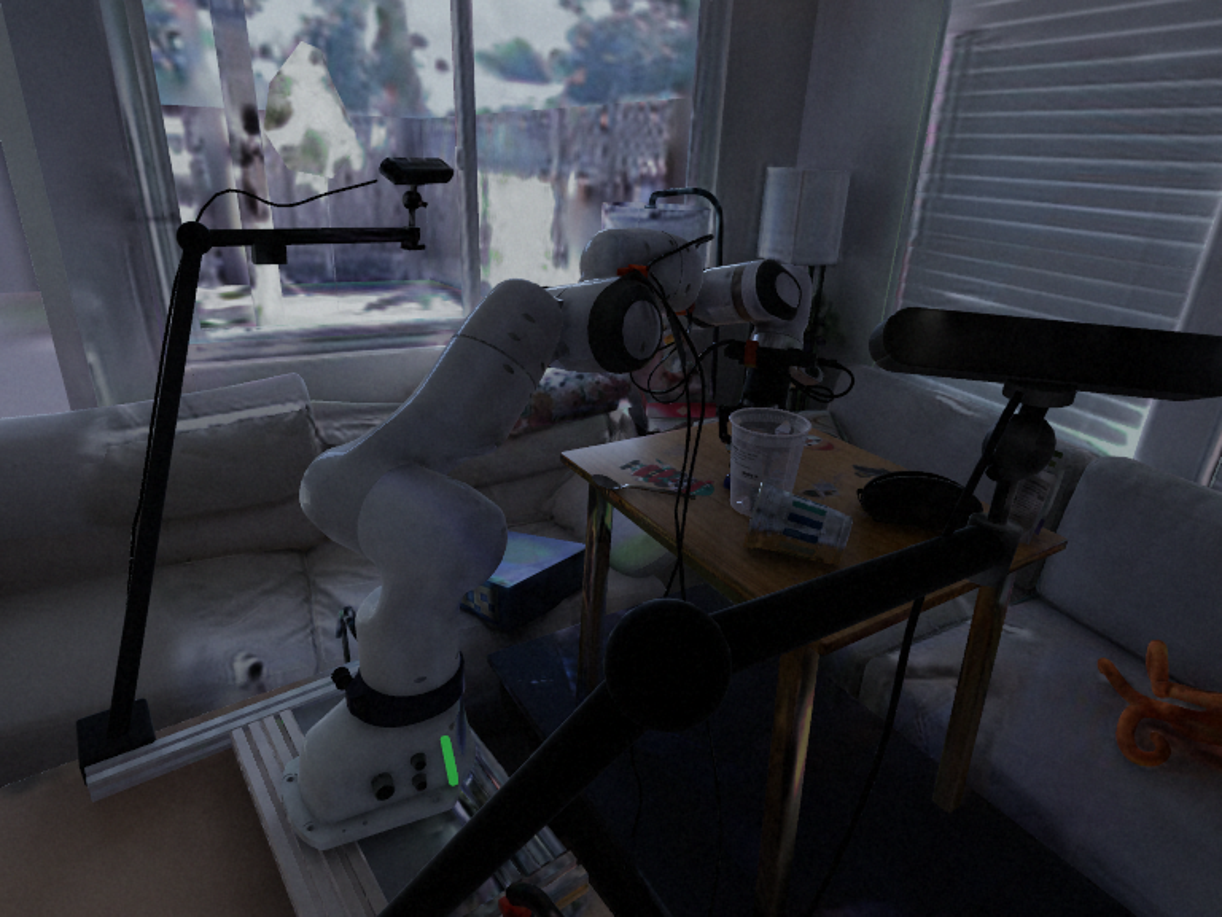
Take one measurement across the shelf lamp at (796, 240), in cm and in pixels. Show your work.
Real span ≈ 29.7 cm
Opposite edges: (759, 236), (839, 246)
Span in pixels = √((839 − 759)² + (246 − 236)²) = 81 px
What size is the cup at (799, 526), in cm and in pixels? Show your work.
Real span ≈ 12.3 cm
Opposite edges: (752, 513), (847, 541)
Span in pixels = √((847 − 752)² + (541 − 513)²) = 99 px
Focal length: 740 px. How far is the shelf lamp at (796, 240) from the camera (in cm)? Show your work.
Depth = focal length × real span ÷ span in pixels = 740 × 29.7 ÷ 81 = 271.3 cm
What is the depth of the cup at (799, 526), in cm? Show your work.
Depth = focal length × real span ÷ span in pixels = 740 × 12.3 ÷ 99 = 91.9 cm
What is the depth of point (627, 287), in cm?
85.3
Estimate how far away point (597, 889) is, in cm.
154.1
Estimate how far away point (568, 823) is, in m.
1.557
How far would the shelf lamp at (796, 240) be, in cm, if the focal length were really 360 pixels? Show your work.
Depth = focal length × real span ÷ span in pixels = 360 × 29.7 ÷ 81 = 132.0 cm
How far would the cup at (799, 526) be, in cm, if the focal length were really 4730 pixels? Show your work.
Depth = focal length × real span ÷ span in pixels = 4730 × 12.3 ÷ 99 = 587.7 cm
